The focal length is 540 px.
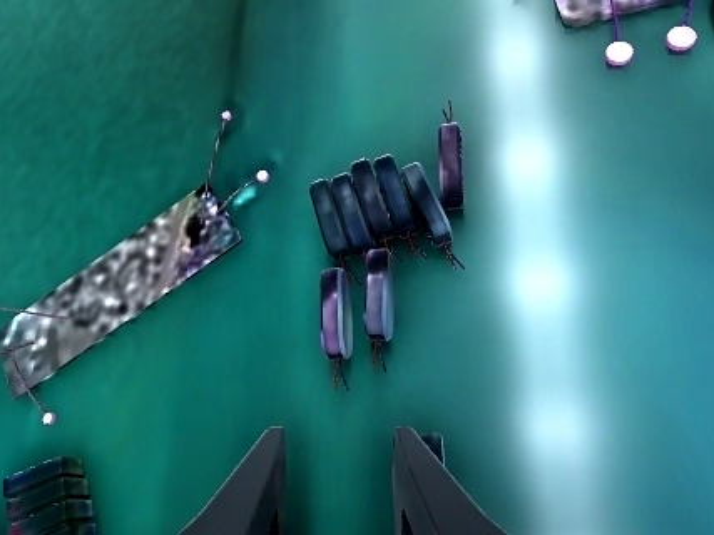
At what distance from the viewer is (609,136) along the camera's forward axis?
0.131 metres

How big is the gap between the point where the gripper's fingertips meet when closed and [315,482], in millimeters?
18

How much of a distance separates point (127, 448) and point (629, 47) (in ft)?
0.523

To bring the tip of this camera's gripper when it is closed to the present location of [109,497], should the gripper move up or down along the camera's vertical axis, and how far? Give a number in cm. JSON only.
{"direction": "down", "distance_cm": 1.9}

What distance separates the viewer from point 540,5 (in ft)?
0.488

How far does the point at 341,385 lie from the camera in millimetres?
126

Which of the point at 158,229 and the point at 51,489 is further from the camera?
the point at 158,229

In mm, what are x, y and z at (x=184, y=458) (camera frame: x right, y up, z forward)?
(-41, -46, 129)

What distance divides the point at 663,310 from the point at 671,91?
0.180ft

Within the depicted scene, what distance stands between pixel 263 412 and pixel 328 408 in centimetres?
1.6

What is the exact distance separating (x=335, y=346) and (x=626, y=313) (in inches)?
2.48

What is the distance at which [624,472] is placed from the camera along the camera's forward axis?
107 millimetres

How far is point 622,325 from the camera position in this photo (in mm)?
116

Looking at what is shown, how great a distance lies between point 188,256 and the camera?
145 mm

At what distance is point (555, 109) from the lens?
13.7cm

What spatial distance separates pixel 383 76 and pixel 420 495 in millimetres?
115

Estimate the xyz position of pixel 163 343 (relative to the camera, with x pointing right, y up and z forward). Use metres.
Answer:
(-0.051, -0.020, 0.141)

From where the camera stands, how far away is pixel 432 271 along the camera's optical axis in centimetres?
13.0

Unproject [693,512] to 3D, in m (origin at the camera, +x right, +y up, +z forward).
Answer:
(0.063, -0.046, 0.102)

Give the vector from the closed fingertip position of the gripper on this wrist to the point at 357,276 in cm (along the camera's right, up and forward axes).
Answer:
(0.3, 3.4, 2.7)

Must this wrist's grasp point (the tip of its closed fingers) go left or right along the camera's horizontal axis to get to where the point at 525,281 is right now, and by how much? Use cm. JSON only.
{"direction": "right", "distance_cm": 4.2}

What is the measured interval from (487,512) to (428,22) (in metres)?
0.129

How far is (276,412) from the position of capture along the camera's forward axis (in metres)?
0.128

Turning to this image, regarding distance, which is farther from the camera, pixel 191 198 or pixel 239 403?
pixel 191 198
